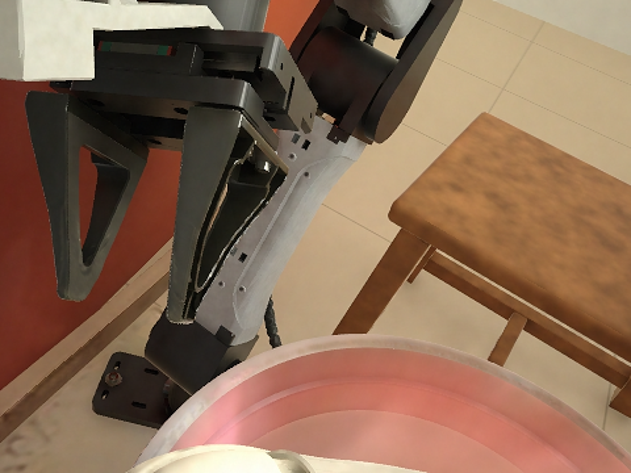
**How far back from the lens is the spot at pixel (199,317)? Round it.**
20 in from the camera.

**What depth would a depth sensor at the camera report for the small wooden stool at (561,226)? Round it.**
About 22 in from the camera.

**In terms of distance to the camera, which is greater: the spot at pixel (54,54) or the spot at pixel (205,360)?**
The spot at pixel (205,360).

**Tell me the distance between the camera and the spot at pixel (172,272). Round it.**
9 in or so.

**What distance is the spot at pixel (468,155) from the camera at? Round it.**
Roughly 24 in.

